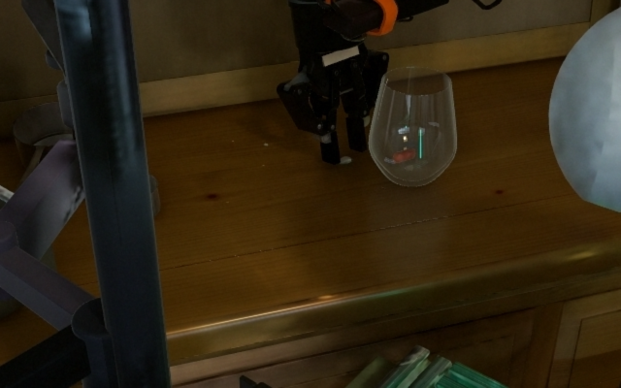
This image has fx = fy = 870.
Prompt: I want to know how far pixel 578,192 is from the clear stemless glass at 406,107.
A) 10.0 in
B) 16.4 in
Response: B

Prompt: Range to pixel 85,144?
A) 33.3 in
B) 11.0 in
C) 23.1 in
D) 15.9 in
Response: D

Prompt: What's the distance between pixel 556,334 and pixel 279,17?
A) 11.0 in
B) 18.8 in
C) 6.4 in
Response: B

